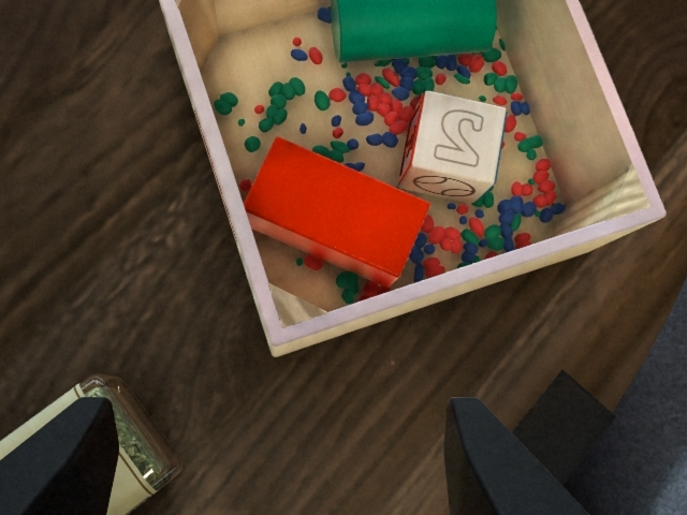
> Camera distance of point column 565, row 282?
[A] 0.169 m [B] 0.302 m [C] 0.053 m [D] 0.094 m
[B] 0.302 m
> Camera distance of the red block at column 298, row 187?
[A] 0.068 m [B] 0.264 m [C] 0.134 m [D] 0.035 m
[B] 0.264 m
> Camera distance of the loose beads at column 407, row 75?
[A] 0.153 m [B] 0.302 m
[B] 0.302 m
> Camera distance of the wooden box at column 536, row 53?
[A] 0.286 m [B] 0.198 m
[A] 0.286 m
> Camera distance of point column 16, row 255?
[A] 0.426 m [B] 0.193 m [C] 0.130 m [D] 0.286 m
[D] 0.286 m
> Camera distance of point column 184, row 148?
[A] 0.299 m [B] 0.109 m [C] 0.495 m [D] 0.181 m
[A] 0.299 m
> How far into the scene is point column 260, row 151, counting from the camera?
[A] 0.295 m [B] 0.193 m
[A] 0.295 m
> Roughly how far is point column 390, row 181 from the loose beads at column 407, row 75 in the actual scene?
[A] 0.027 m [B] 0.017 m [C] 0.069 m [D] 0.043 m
[D] 0.043 m
